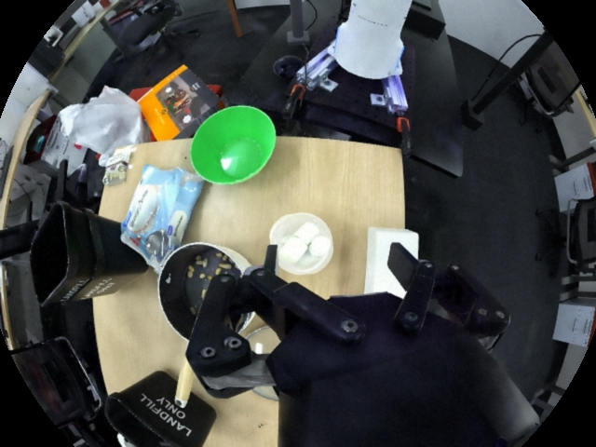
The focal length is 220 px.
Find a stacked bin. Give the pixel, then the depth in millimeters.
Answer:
(62, 242), 246 millimeters

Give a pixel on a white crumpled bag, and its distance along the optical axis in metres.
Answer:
(94,120), 0.421 metres

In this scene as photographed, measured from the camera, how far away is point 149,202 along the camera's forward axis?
325 mm

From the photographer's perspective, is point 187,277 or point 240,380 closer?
point 240,380

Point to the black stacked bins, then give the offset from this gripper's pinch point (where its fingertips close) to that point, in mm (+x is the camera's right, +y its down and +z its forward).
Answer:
[115,269], offset (-329, 57, 95)

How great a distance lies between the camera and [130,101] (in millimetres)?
564

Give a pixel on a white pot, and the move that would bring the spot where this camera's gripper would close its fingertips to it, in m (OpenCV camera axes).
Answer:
(171, 297), offset (-0.251, 0.111, 0.153)

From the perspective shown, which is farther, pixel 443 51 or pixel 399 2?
pixel 443 51

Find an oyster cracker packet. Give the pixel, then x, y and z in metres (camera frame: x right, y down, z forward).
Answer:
(115, 169), at (-0.460, -0.138, 0.403)

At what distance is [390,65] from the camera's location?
361 mm

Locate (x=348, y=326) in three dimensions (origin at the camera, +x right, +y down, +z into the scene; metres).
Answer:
(0.018, 0.036, 0.068)

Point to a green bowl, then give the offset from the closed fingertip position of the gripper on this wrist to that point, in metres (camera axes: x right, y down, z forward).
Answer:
[234, 143], offset (-0.158, -0.181, 0.237)

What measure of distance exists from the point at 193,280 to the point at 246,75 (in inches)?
20.20

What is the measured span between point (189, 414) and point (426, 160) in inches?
28.81

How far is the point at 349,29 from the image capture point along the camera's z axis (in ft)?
1.006

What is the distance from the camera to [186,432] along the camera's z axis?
0.214 metres

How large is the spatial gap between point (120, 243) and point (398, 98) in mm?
645

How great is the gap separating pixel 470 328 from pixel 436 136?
525 millimetres

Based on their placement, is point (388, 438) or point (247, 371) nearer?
point (388, 438)

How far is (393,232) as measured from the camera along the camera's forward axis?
1.053ft

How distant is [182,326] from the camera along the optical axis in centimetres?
30.3

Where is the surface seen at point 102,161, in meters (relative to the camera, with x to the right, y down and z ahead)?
(-0.810, -0.257, 0.620)

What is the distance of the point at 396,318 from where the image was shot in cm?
7.2
